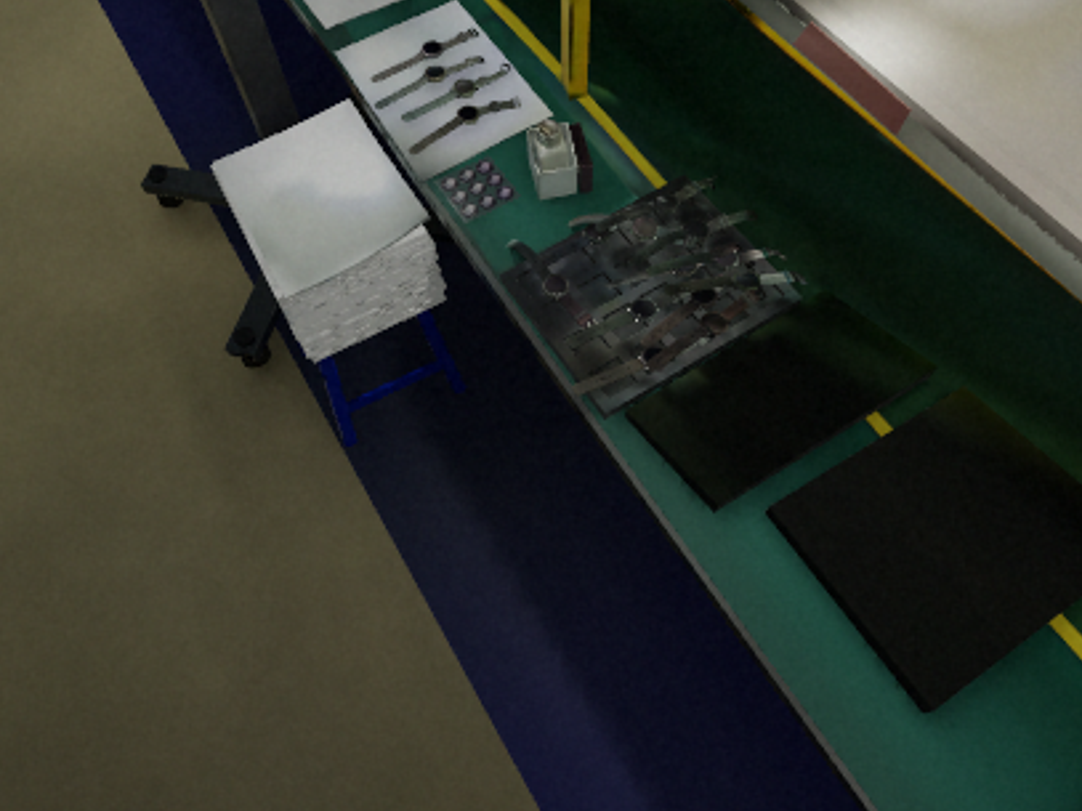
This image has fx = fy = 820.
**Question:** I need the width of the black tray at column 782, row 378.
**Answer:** 0.22 metres.

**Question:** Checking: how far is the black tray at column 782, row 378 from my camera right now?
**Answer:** 1.33 metres.

